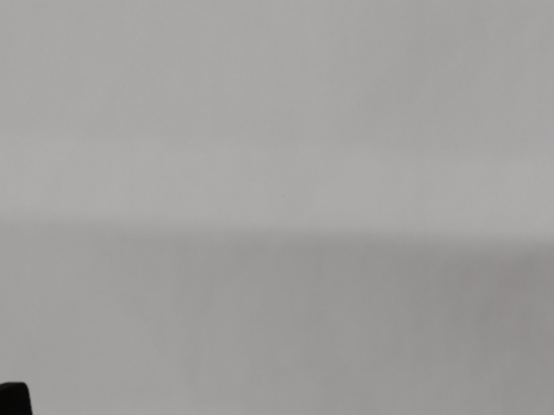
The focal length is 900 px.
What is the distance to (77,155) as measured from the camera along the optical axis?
306 millimetres

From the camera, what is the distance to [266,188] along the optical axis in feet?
0.999

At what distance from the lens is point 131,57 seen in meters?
0.293

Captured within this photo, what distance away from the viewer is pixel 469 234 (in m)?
0.304

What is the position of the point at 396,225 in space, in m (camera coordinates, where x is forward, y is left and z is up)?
(0.305, -0.041, -0.006)

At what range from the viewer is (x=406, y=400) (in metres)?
0.331

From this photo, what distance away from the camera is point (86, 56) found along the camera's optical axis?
0.963 feet

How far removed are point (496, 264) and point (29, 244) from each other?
0.163 m

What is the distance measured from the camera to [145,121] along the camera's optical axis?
0.300 meters

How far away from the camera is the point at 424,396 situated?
32.9 centimetres

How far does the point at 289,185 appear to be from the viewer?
304mm

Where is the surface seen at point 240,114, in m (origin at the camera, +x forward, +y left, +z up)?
(0.296, 0.012, 0.030)

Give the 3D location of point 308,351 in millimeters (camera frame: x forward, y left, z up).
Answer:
(326, -12, -53)
